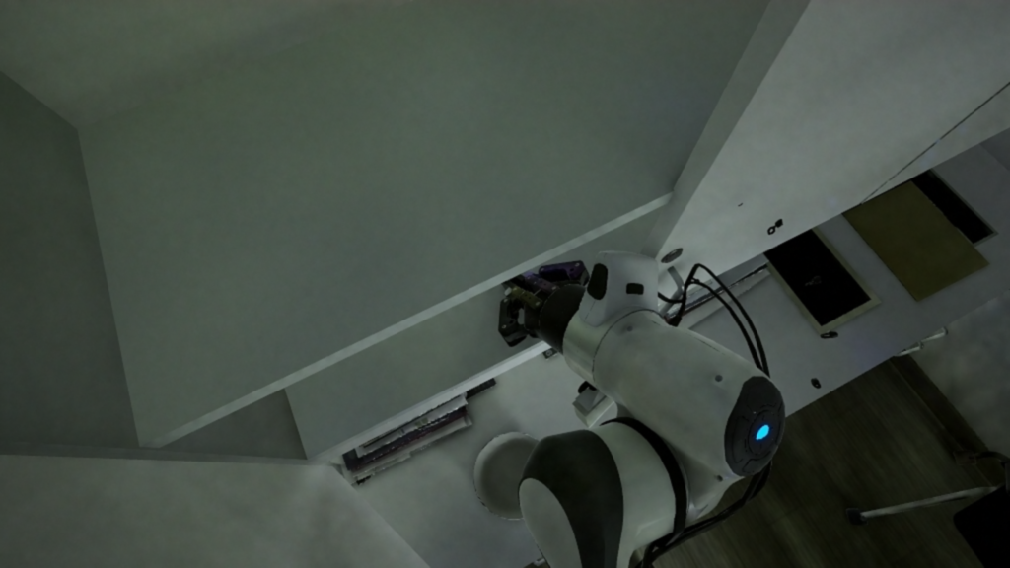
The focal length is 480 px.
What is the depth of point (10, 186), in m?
0.323
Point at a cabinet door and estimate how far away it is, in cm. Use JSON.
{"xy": [979, 124], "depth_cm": 64.1}
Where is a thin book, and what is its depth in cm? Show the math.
Pixel: (360, 451)
Endpoints: (357, 452), (465, 398)
Size in the image = √((465 − 357)² + (452 − 398)²) = 121 px
True size ≈ 26.3 cm
Distance = focal length × true size ÷ size in the image = 480 × 26.3 ÷ 121 = 104.3 cm
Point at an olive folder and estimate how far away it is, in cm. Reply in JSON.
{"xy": [896, 228], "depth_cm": 124.8}
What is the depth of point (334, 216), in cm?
38.7
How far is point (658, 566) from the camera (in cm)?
173.3
